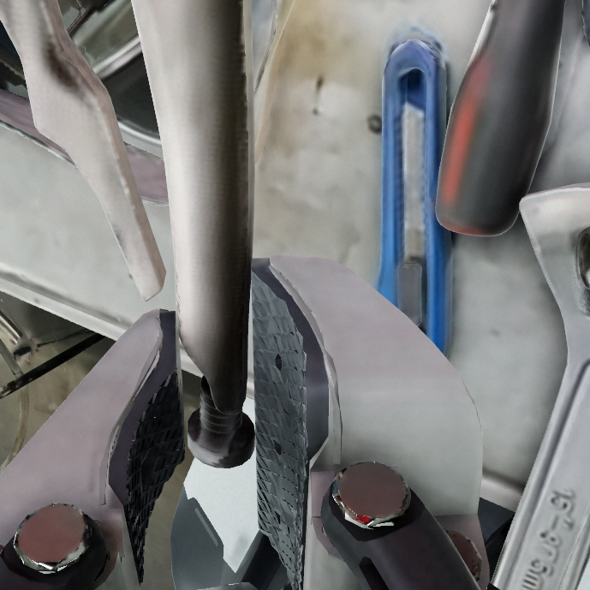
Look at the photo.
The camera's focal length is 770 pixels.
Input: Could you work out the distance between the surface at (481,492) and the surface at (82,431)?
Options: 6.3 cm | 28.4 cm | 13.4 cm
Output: 28.4 cm
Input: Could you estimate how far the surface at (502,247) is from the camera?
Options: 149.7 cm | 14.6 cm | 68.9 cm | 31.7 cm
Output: 31.7 cm
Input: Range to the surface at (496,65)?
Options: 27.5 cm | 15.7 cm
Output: 27.5 cm
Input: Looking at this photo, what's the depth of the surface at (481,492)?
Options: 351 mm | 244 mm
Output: 351 mm
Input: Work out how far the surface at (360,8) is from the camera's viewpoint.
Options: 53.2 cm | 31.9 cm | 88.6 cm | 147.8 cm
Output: 31.9 cm
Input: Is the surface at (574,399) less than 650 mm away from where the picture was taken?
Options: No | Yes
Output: Yes
